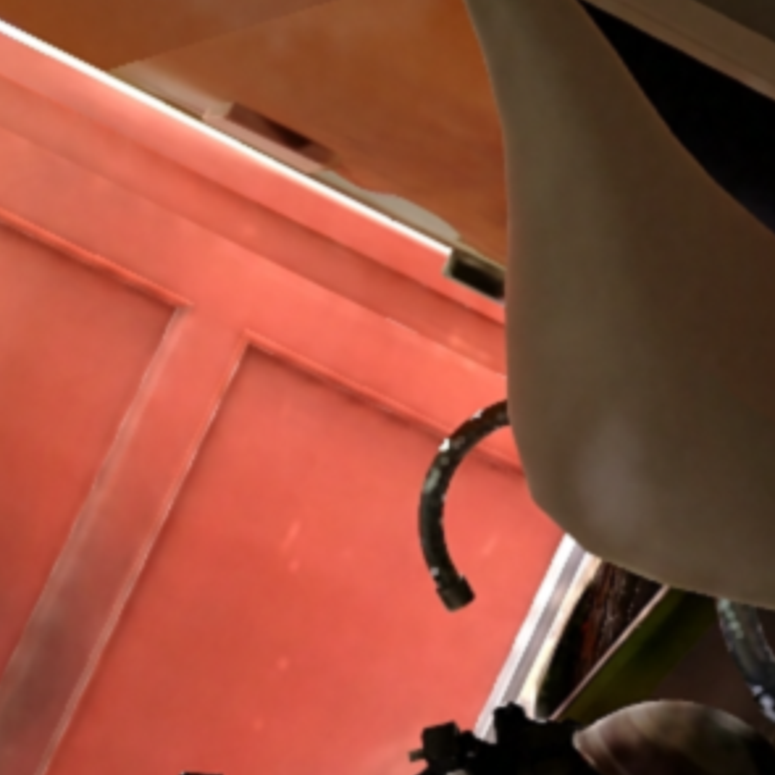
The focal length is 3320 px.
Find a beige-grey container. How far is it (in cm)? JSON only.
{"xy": [644, 395], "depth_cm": 126.9}
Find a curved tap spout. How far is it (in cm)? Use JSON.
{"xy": [434, 482], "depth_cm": 219.8}
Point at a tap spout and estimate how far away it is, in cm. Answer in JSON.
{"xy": [760, 663], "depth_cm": 160.4}
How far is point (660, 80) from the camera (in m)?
1.400
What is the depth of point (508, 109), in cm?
129.6
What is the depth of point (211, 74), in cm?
220.1
